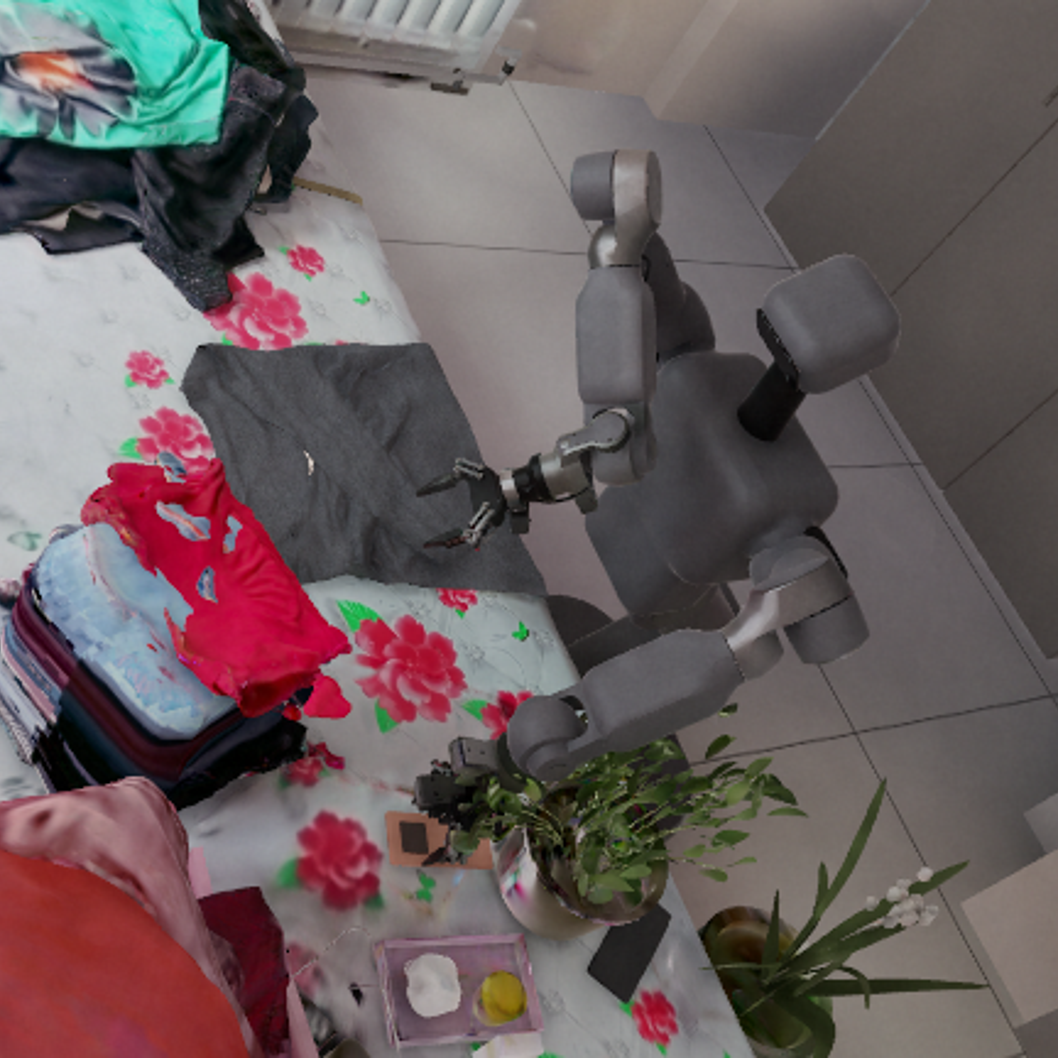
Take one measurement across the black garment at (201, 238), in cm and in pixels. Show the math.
Physical size ≈ 32.8 cm
Opposite edges: (196, 308), (212, 117)
Apparent size = sqrt((212 - 196)^2 + (308 - 117)^2) = 192 px
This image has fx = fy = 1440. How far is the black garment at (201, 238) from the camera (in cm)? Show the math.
Distance from the camera = focal length * physical size / apparent size = 1440 * 32.8 / 192 = 246.0 cm
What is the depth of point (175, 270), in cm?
241.4
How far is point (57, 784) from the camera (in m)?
1.746
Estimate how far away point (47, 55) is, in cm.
227.7
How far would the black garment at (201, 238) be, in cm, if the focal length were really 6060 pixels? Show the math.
Distance from the camera = focal length * physical size / apparent size = 6060 * 32.8 / 192 = 1035.2 cm
